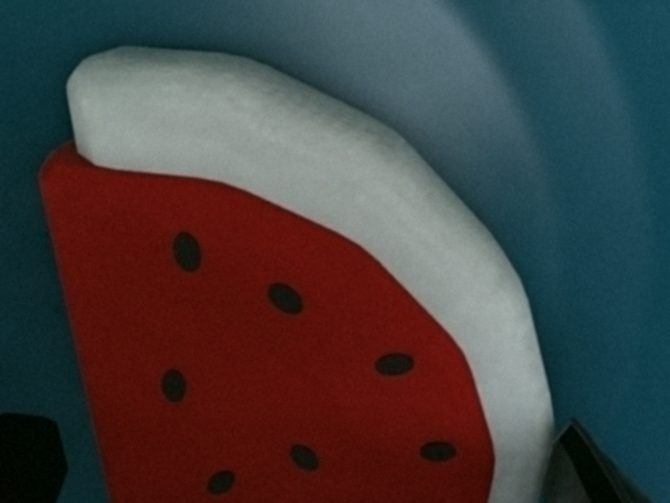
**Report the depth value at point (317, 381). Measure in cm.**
9.0 cm or so.

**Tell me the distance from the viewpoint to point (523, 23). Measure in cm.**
Point (523, 23) sits about 9.6 cm away.

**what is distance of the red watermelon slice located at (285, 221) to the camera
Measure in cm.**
Roughly 8.0 cm.

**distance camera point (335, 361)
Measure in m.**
The camera is 0.089 m from point (335, 361).

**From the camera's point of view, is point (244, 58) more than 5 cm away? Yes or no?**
yes

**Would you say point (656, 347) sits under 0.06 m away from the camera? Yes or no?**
no

